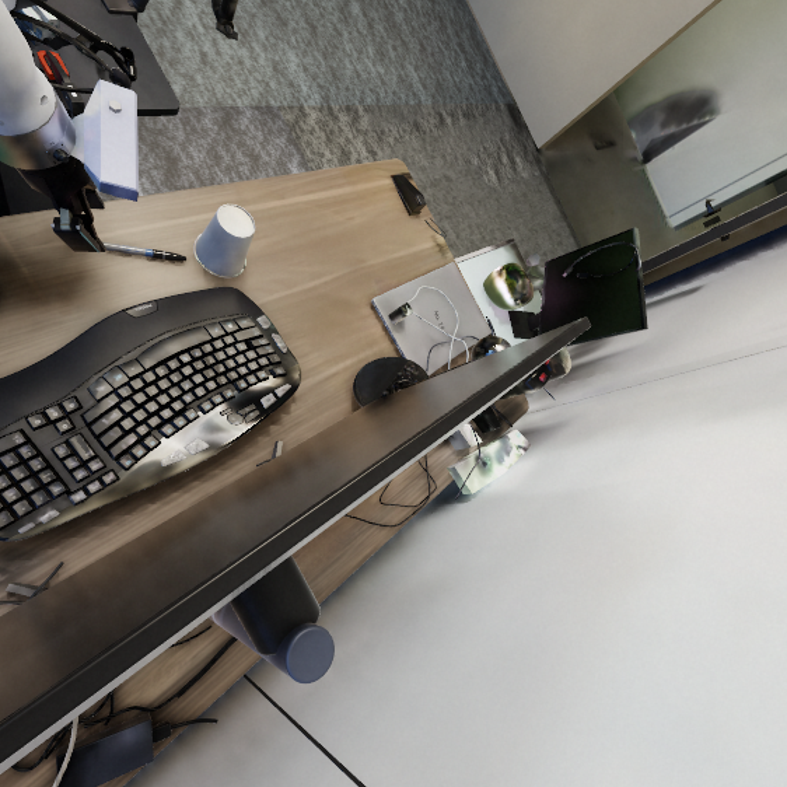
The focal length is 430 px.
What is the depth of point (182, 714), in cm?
60.2
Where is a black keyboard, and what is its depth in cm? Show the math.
Position in the image: (157, 371)
Opposite edges: (75, 338), (150, 487)
Size in the image = sqrt((150 - 75)^2 + (487 - 338)^2) = 167 px
Actual size ≈ 23.6 cm
Distance = focal length * actual size / size in the image = 430 * 23.6 / 167 = 60.8 cm
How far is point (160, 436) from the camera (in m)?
0.619
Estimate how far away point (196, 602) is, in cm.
19.7
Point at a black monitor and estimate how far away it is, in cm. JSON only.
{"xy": [55, 675], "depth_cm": 17.6}
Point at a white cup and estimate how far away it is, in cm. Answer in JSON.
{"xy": [224, 242], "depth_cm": 69.8}
